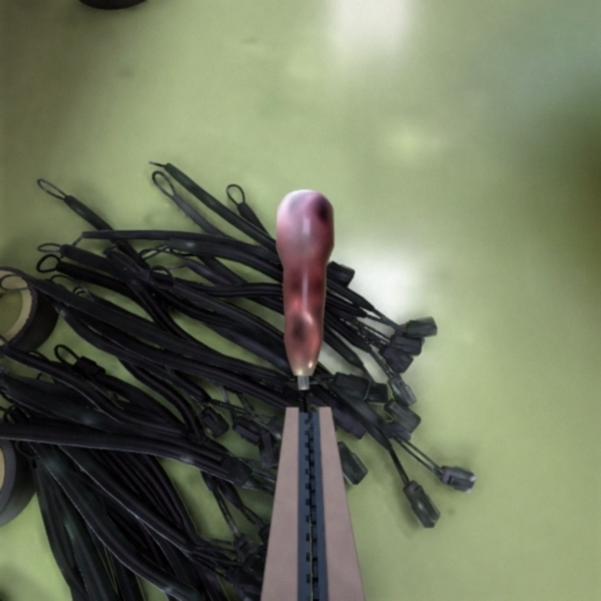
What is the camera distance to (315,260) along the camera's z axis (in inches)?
5.24

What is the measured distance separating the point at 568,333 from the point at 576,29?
219 mm

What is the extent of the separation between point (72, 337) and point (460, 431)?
0.700 feet

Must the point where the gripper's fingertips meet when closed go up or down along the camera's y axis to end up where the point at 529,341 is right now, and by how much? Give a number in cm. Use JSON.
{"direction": "up", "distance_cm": 2.5}

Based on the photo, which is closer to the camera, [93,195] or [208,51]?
[93,195]

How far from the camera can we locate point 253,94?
0.763 ft

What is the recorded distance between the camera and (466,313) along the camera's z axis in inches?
7.31

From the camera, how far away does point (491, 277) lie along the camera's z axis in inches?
7.50

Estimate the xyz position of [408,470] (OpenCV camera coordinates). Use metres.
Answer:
(0.052, 0.083, 0.166)

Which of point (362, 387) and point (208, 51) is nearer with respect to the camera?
point (362, 387)

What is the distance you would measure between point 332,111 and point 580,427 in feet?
0.751

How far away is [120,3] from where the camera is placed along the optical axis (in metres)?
0.255

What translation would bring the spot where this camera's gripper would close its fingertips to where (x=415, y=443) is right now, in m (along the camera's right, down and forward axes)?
(0.054, 0.025, 0.049)

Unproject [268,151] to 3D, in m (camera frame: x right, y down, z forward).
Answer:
(-0.021, -0.096, 0.219)

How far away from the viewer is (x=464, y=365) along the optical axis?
178 mm

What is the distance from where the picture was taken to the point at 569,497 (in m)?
0.160

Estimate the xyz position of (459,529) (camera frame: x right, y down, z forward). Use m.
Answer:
(0.074, 0.106, 0.158)

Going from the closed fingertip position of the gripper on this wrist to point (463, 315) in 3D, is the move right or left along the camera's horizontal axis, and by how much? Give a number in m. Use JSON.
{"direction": "right", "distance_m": 0.086}

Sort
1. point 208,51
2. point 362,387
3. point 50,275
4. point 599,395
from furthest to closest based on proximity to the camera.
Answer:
point 208,51
point 50,275
point 599,395
point 362,387

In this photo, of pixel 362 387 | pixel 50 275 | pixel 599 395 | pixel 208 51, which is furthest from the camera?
pixel 208 51

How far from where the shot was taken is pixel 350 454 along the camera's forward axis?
154 mm

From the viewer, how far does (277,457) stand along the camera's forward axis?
0.157 m

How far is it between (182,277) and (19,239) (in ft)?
0.353

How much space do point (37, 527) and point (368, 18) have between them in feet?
1.217

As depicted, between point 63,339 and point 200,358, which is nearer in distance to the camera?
point 200,358

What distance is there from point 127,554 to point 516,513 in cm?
17.6

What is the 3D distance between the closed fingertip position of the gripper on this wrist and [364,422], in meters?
0.050
